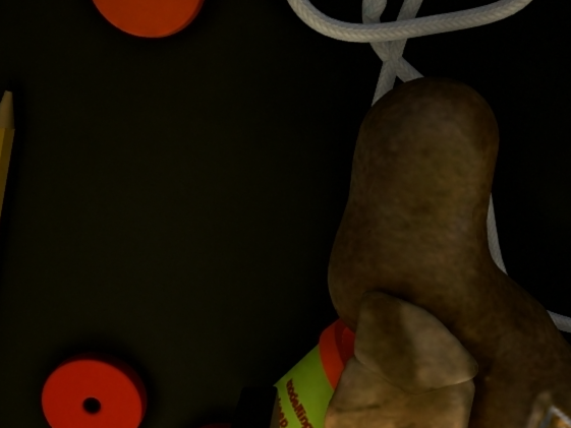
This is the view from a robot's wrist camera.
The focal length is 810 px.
Tell me by how much the spot at pixel (297, 117) is farther from the camera than the spot at pixel (406, 119). Use a full sentence. Answer: In this image, the spot at pixel (297, 117) is behind the spot at pixel (406, 119) by roughly 2.0 in.
Tell me by how much the spot at pixel (425, 160) is farther from the camera than the spot at pixel (243, 392). Use a full sentence. Answer: In this image, the spot at pixel (425, 160) is behind the spot at pixel (243, 392) by roughly 2.8 in.
What's the depth of the spot at pixel (302, 406) in this frame? Use a full sentence. Answer: The estimated depth of the spot at pixel (302, 406) from the camera is 9.9 in.
